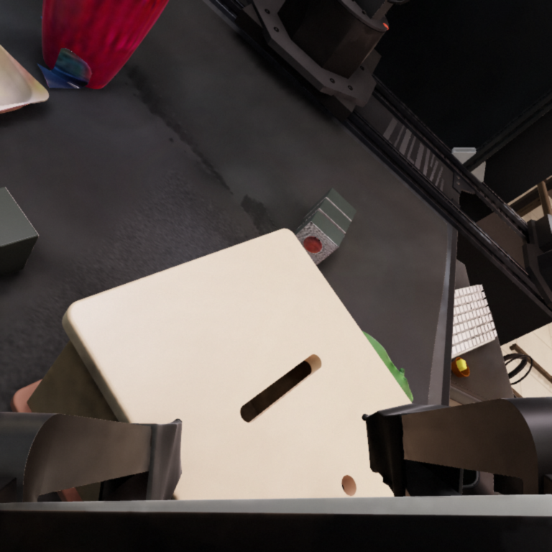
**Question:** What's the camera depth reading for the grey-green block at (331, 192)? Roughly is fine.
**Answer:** Roughly 19 inches

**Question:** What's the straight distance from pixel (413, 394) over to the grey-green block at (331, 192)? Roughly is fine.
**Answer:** Roughly 8 inches

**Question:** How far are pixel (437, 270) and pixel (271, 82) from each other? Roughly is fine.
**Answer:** Roughly 12 inches

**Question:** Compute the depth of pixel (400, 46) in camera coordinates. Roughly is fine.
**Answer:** Roughly 32 inches

